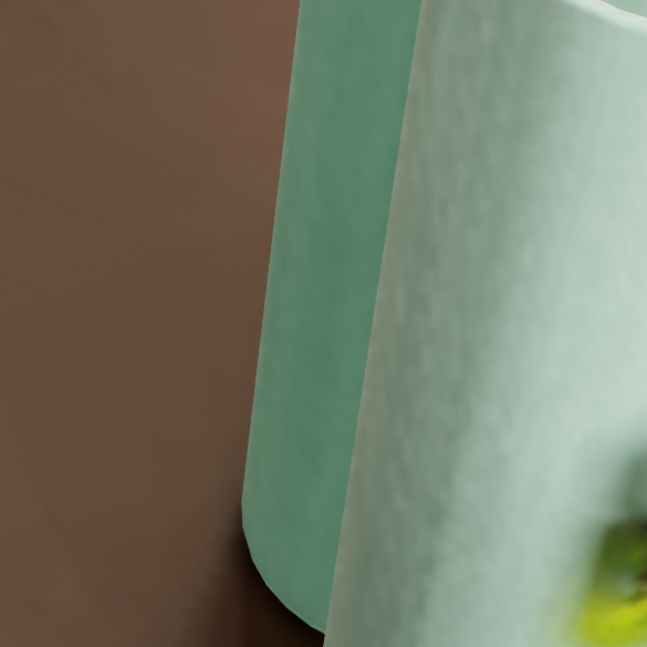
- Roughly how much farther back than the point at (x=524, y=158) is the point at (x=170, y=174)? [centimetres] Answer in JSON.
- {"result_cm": 31.6}
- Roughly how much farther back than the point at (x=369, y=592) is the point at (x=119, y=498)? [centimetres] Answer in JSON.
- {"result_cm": 14.4}
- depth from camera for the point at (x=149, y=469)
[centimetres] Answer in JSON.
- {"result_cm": 77.4}
